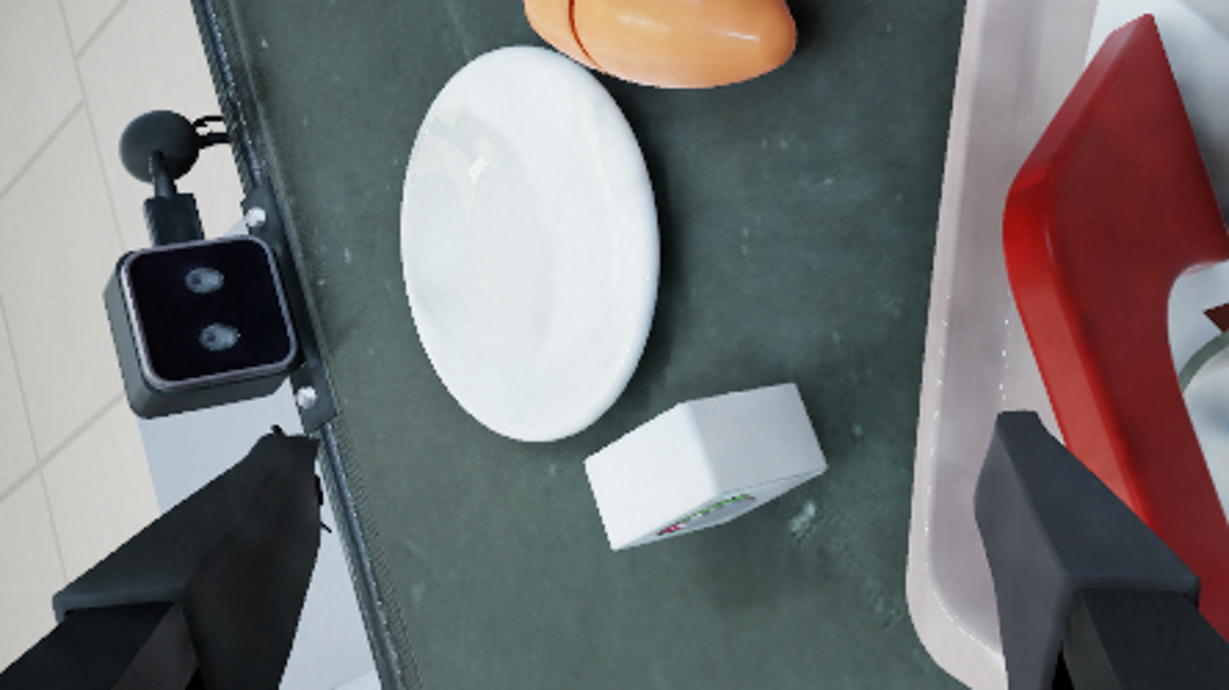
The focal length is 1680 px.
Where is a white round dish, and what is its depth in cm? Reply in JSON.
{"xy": [515, 327], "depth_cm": 43.8}
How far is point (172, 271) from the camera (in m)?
0.49
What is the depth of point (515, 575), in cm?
44.6
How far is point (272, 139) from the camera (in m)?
0.52
